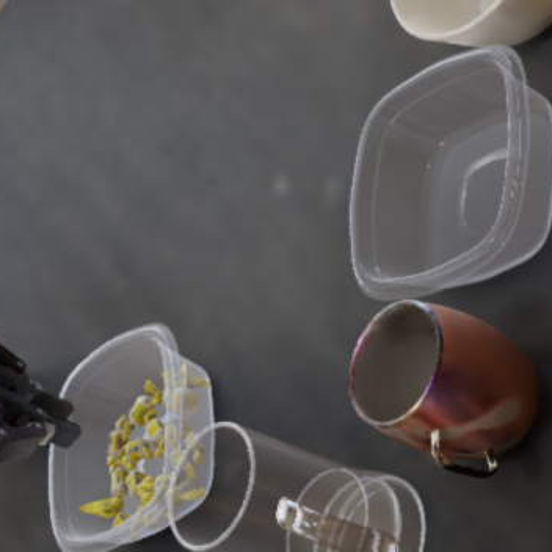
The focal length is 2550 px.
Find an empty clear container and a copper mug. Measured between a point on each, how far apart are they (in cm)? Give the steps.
Empty clear container: pixel (416, 185), depth ≈ 187.1 cm
Copper mug: pixel (455, 411), depth ≈ 165.5 cm
Difference across the image ≈ 13.9 cm
Depth difference = 187.1 - 165.5 = 21.6 cm
Straight-line distance = √(difference across the image² + depth difference²) = √(13.9² + 21.6²) = 25.7 cm
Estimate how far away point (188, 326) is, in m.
2.060
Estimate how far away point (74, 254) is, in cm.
223.7
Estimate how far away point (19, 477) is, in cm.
218.1
